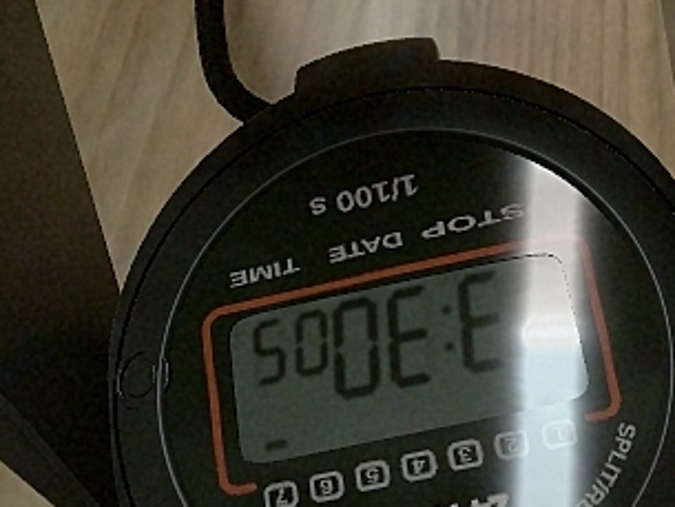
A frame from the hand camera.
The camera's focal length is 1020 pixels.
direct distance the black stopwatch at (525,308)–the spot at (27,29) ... 2 inches
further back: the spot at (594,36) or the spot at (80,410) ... The spot at (594,36)
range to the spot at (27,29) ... 4 inches
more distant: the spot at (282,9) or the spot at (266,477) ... The spot at (282,9)
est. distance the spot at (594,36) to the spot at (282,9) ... 3 inches
